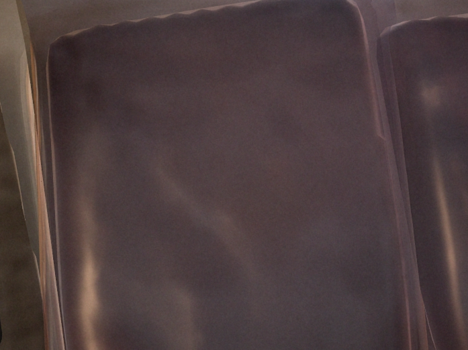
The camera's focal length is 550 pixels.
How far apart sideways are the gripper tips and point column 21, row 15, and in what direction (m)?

0.051 m to the left.

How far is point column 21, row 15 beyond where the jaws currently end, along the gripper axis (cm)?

Approximately 6.6 cm.

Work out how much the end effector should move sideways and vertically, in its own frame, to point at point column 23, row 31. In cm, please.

5.0 cm to the left, 2.8 cm up.

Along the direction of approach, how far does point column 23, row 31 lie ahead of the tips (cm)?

Approximately 6.5 cm.

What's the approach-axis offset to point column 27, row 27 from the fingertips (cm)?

Approximately 6.5 cm.

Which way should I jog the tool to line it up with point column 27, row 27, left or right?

Left.

